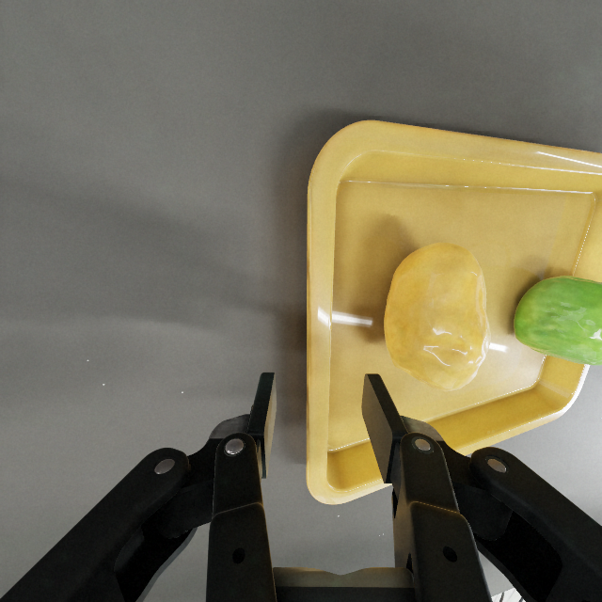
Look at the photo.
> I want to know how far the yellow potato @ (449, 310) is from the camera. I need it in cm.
The camera sees the yellow potato @ (449, 310) at a depth of 14.1 cm.
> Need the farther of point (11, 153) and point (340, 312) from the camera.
Comparing point (11, 153) with point (340, 312), the object at greater depth is point (340, 312).
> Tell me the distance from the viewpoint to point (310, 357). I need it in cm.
The z-distance from the camera to point (310, 357) is 15.7 cm.
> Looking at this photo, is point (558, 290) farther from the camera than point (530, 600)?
Yes
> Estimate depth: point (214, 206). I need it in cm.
Point (214, 206) lies at roughly 14.5 cm from the camera.
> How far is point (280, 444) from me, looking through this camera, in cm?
From the look of it, point (280, 444) is 21.0 cm from the camera.
